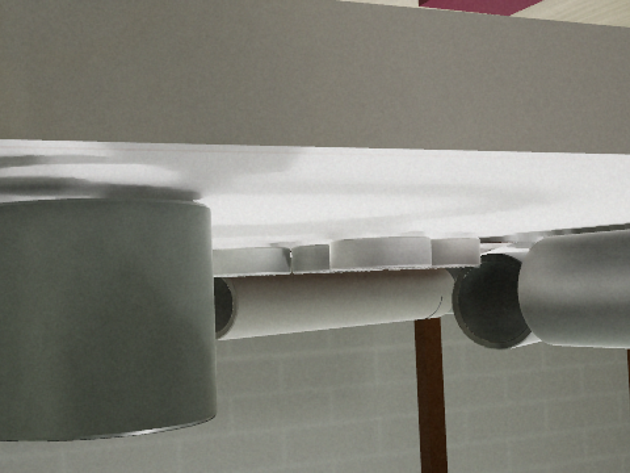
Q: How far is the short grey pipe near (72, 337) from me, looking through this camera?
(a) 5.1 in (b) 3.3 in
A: (b)
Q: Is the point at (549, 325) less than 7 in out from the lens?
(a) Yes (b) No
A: (b)
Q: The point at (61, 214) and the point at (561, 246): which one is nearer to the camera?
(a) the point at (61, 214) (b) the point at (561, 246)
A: (a)
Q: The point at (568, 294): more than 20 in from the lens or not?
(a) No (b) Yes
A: (a)
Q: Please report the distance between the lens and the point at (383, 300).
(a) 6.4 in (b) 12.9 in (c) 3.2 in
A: (b)
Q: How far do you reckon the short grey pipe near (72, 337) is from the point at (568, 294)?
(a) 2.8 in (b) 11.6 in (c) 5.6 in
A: (c)
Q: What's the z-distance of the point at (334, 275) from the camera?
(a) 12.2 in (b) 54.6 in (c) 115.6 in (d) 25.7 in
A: (a)
